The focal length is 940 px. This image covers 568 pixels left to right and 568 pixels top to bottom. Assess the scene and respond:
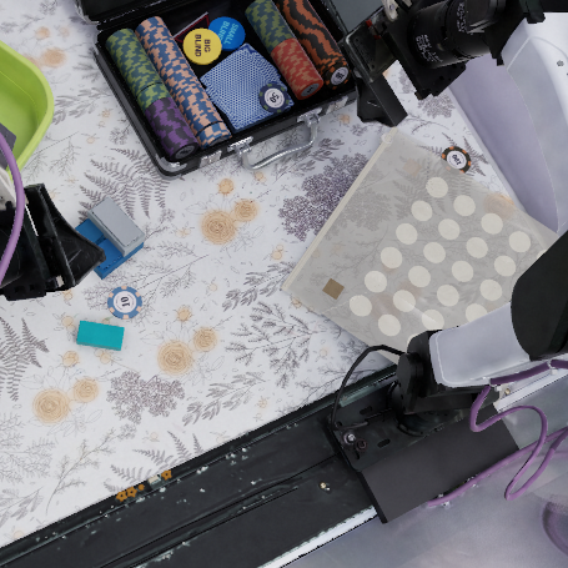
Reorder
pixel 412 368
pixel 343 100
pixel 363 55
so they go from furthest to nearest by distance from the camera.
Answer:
pixel 343 100 → pixel 412 368 → pixel 363 55

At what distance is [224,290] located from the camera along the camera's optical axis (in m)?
1.097

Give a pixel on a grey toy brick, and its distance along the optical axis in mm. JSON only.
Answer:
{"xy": [122, 230], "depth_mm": 1049}

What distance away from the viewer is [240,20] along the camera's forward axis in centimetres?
122.7

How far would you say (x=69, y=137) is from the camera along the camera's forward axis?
44.14 inches

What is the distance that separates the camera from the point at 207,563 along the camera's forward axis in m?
0.982

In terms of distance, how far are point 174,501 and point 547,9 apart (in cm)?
60.8

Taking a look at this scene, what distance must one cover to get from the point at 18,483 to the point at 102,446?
0.318 feet

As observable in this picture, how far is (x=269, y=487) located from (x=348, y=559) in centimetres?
11.4

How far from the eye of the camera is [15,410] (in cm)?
99.5

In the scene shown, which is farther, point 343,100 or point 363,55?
point 343,100

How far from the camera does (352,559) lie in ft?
3.341

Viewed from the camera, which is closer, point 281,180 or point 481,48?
point 481,48

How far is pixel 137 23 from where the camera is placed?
116.2 centimetres

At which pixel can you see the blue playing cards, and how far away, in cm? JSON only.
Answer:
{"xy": [221, 83], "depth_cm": 116.7}

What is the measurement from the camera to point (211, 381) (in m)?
1.055

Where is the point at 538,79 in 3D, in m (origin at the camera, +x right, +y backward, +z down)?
(0.192, -0.724, -0.155)

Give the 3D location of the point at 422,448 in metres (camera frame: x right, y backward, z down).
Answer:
(0.153, -1.058, 0.184)

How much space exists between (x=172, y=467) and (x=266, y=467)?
0.103 metres
